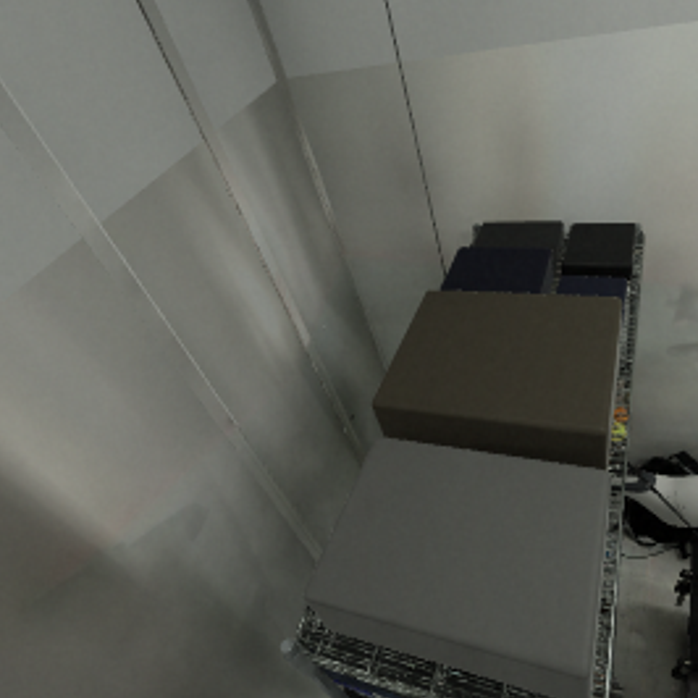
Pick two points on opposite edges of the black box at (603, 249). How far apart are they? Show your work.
Physical size ≈ 18.7 cm
Endpoints: (565, 246), (634, 252)
Apparent size = √((634 − 565)² + (252 − 246)²) = 69 px
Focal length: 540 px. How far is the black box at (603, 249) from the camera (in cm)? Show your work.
Depth = focal length × physical size / apparent size = 540 × 18.7 / 69 = 146.3 cm
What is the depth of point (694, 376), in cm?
206.7
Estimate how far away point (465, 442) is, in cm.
107.7
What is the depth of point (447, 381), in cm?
109.2
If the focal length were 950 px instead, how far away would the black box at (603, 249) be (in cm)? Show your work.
Depth = focal length × physical size / apparent size = 950 × 18.7 / 69 = 257.5 cm
